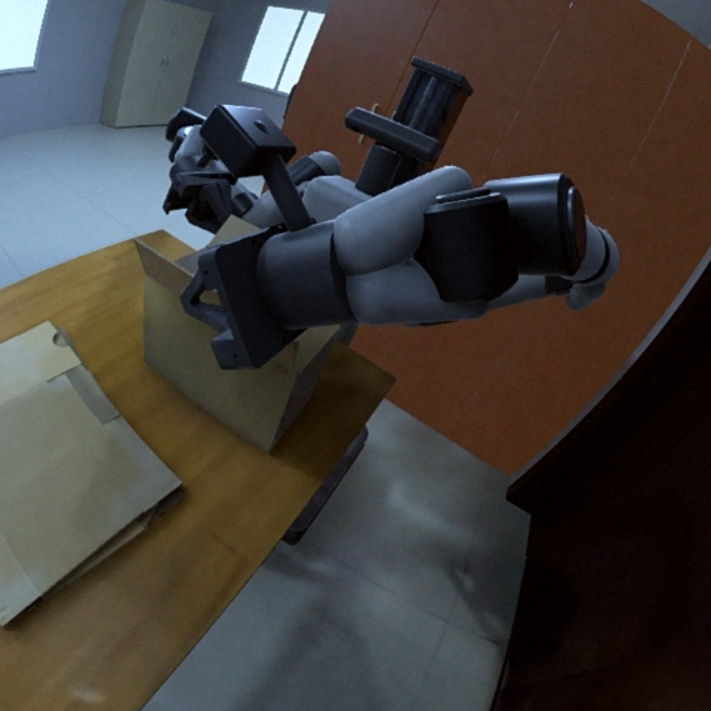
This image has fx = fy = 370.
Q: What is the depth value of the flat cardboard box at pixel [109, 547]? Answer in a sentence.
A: The distance from the camera to the flat cardboard box at pixel [109, 547] comes out to 9.5 inches.
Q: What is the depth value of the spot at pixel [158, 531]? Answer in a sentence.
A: The distance from the camera to the spot at pixel [158, 531] comes out to 11.0 inches.
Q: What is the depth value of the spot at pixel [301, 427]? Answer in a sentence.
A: The distance from the camera to the spot at pixel [301, 427] comes out to 17.2 inches.
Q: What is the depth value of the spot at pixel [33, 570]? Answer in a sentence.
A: The distance from the camera to the spot at pixel [33, 570] comes out to 7.3 inches.
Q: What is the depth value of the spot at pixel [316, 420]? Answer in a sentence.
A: The distance from the camera to the spot at pixel [316, 420] comes out to 17.9 inches.
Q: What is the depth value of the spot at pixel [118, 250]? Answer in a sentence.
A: The distance from the camera to the spot at pixel [118, 250] comes out to 21.8 inches.
